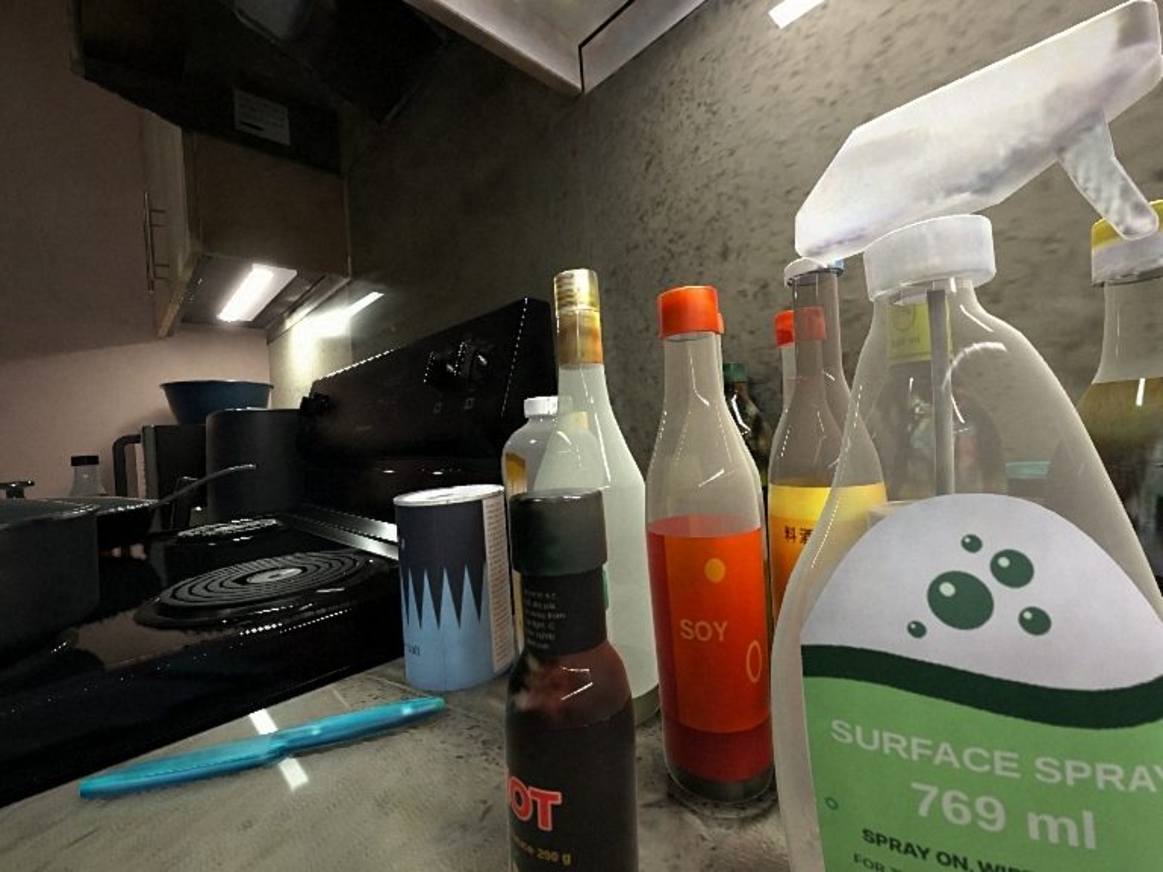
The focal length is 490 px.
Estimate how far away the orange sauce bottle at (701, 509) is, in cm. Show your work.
Physical size: about 22.2 cm
Edges: (690, 333), (721, 802)
Size in the image = sqrt((721 - 690)^2 + (802 - 333)^2) = 470 px
Distance = focal length * physical size / size in the image = 490 * 22.2 / 470 = 23.1 cm
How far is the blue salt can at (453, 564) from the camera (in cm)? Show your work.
Physical size: about 14.8 cm
Edges: (448, 487), (461, 688)
Size in the image = sqrt((461 - 448)^2 + (688 - 487)^2) = 201 px
Distance = focal length * physical size / size in the image = 490 * 14.8 / 201 = 36.1 cm
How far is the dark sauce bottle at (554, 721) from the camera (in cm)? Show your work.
Physical size: about 4.5 cm
Edges: (504, 723), (634, 718)
Size in the image = sqrt((634 - 504)^2 + (723 - 718)^2) = 130 px
Distance = focal length * physical size / size in the image = 490 * 4.5 / 130 = 17.0 cm
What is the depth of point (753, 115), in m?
0.44
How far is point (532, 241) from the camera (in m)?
0.67
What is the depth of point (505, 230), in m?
0.71
